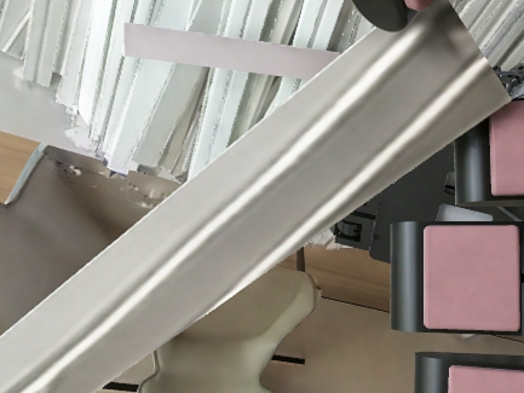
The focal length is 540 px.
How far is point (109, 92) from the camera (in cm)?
61.6
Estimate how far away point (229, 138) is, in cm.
64.2
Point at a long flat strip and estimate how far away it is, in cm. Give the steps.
Pixel: (286, 65)
Edge pixels: (227, 68), (231, 37)
Size in the image = sqrt((231 - 227)^2 + (68 - 37)^2) = 31 px
Physical size ≈ 3.1 cm
Depth = focal length * physical size / size in the image = 540 * 3.1 / 31 = 54.0 cm
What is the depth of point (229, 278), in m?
0.153
